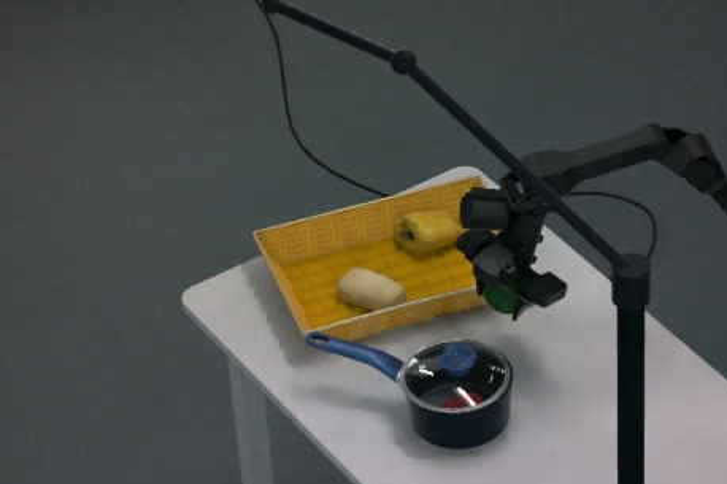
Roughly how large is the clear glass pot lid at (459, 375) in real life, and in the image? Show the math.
True size: about 17.1 cm
Opposite edges: (400, 375), (510, 375)
Size in the image = 510 - 400 = 110 px
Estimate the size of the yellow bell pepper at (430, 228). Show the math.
True size: about 10.1 cm
Opposite edges: (396, 240), (453, 221)
Size in the image = sqrt((453 - 396)^2 + (240 - 221)^2) = 60 px
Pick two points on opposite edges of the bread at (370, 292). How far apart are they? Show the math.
True size: about 5.9 cm
Opposite edges: (366, 307), (377, 273)
Size in the image = sqrt((377 - 366)^2 + (307 - 273)^2) = 36 px
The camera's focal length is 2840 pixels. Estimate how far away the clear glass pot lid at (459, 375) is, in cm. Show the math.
Depth = focal length * true size / size in the image = 2840 * 17.1 / 110 = 441.5 cm
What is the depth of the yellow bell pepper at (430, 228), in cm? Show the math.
Depth = focal length * true size / size in the image = 2840 * 10.1 / 60 = 478.1 cm
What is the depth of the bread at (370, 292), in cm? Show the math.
Depth = focal length * true size / size in the image = 2840 * 5.9 / 36 = 465.4 cm
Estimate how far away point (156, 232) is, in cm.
605.2
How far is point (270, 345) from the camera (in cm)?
460.8
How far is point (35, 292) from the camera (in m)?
5.917
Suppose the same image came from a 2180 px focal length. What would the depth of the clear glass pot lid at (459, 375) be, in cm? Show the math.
Depth = focal length * true size / size in the image = 2180 * 17.1 / 110 = 338.9 cm
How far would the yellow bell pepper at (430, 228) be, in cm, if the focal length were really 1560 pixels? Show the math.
Depth = focal length * true size / size in the image = 1560 * 10.1 / 60 = 262.6 cm
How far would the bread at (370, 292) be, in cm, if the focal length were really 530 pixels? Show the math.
Depth = focal length * true size / size in the image = 530 * 5.9 / 36 = 86.9 cm
